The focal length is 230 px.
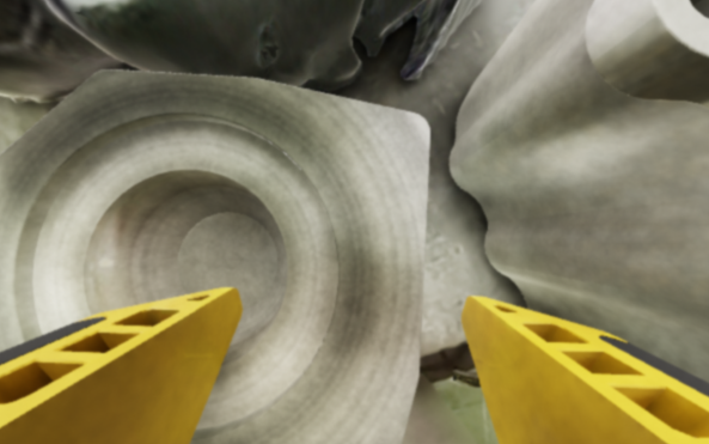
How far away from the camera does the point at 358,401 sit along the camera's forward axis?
81 mm

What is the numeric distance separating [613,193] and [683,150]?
0.024 meters

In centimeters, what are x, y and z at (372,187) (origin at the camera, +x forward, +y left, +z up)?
(8.6, -0.7, 1.3)

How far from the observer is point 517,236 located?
5.46 inches

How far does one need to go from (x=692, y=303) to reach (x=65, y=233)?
0.217m

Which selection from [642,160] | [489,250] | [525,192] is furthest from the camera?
[489,250]

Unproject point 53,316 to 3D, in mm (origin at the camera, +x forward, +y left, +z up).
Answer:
(89, 117, -37)

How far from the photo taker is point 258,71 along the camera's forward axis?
0.497ft

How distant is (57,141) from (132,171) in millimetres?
26

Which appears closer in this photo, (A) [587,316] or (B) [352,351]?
(B) [352,351]

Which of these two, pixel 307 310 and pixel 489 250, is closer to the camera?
pixel 307 310

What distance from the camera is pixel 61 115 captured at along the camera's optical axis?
8.9 centimetres

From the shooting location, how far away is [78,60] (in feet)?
0.501

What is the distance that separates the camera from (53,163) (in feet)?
0.287

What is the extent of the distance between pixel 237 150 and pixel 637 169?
144 mm

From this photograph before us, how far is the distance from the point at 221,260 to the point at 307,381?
76mm

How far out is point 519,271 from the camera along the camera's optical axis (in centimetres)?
14.2

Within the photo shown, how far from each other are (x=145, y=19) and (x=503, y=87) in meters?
0.169

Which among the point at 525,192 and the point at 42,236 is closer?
the point at 42,236

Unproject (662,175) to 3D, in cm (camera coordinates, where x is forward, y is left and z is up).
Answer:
(7.2, -9.7, 1.4)

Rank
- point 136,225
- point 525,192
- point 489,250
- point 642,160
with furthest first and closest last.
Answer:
1. point 489,250
2. point 525,192
3. point 136,225
4. point 642,160

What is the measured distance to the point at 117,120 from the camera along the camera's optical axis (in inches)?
3.48

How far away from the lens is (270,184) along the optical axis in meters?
0.091
